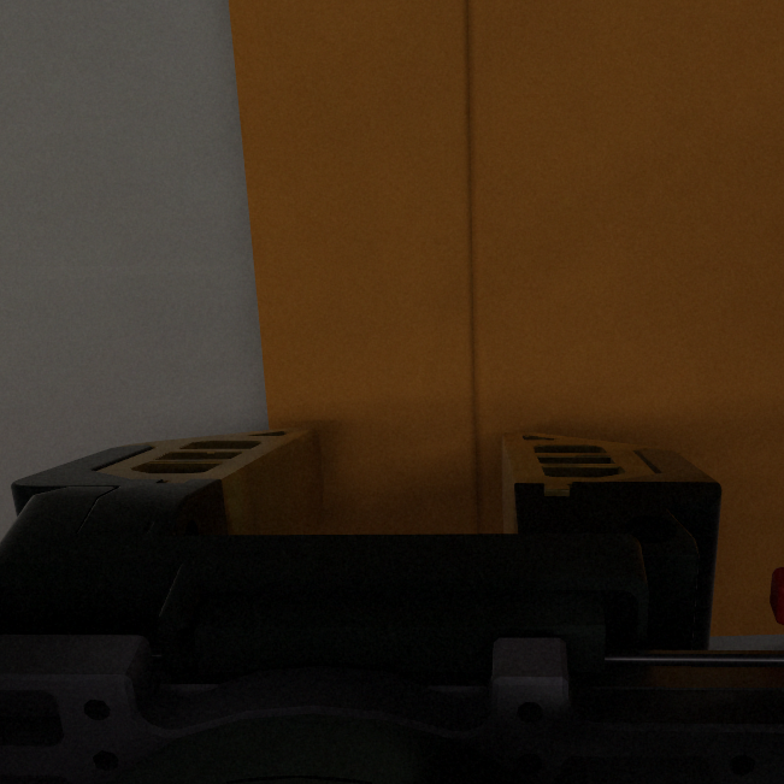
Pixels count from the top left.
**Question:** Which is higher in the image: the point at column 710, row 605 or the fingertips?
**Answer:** The fingertips are higher in the image.

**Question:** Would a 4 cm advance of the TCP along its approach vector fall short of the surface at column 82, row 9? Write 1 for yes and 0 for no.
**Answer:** 0

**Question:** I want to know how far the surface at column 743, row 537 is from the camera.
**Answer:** Looks like 24.3 cm.

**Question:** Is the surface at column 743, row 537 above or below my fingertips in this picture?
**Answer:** The surface at column 743, row 537 appears below the fingertips in the picture.

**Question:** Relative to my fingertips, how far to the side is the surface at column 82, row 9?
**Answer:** It comes to 5.2 cm left.

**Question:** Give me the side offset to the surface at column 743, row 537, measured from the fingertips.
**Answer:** Close to 6.6 cm right.

